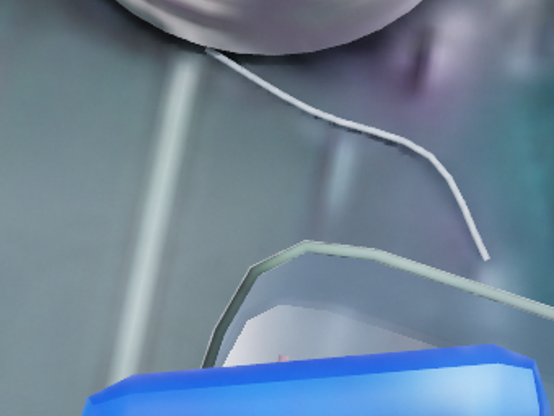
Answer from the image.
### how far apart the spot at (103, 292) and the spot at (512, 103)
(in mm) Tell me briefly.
That's roughly 95 mm.

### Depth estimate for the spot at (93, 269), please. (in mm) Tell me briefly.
239 mm, roughly.

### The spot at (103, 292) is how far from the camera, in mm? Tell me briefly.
Roughly 238 mm from the viewpoint.

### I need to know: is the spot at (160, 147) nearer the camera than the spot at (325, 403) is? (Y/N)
N

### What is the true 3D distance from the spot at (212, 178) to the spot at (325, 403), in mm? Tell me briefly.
122 mm or so.

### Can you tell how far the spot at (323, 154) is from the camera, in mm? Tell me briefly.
It's about 249 mm away.

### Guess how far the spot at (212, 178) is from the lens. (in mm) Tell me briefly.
The spot at (212, 178) sits about 245 mm away.

